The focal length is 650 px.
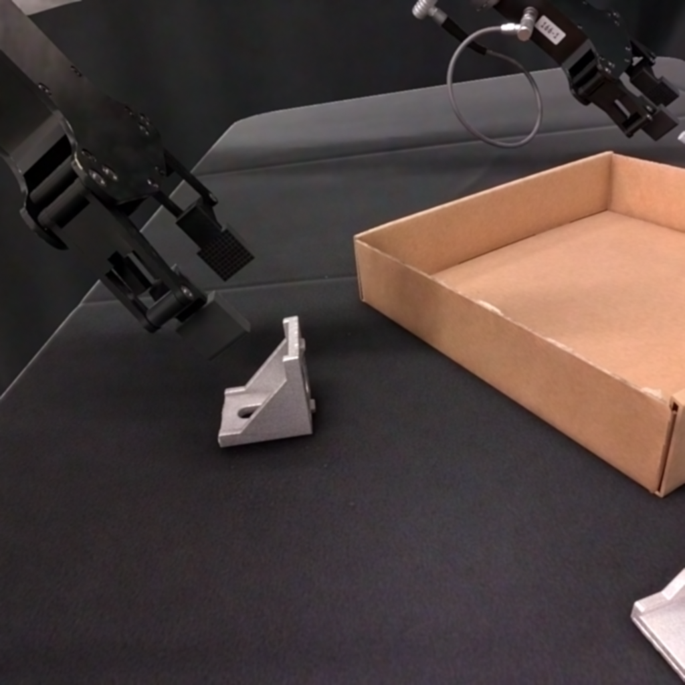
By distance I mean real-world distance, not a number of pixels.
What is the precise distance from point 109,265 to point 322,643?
0.430 feet

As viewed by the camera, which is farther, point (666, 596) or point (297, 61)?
point (297, 61)

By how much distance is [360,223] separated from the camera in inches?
19.30

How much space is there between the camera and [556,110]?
705 millimetres

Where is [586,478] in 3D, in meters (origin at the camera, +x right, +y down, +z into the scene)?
(0.090, 0.050, 0.240)

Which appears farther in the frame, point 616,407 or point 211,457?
point 211,457

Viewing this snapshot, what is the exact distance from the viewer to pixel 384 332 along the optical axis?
0.348m

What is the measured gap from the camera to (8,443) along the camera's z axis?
0.986ft

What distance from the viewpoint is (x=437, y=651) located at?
0.188 meters

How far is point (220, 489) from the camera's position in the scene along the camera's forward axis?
257mm

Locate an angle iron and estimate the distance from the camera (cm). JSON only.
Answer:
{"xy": [275, 414], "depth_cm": 27.0}

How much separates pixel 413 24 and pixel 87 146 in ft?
3.336

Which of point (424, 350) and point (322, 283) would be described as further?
point (322, 283)

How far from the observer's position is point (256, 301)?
1.306 feet

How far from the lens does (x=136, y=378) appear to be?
1.104ft

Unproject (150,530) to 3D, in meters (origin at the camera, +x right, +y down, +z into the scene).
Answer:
(-0.071, 0.070, 0.242)

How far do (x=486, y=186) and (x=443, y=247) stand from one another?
0.159 metres

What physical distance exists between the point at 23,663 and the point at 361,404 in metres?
0.159
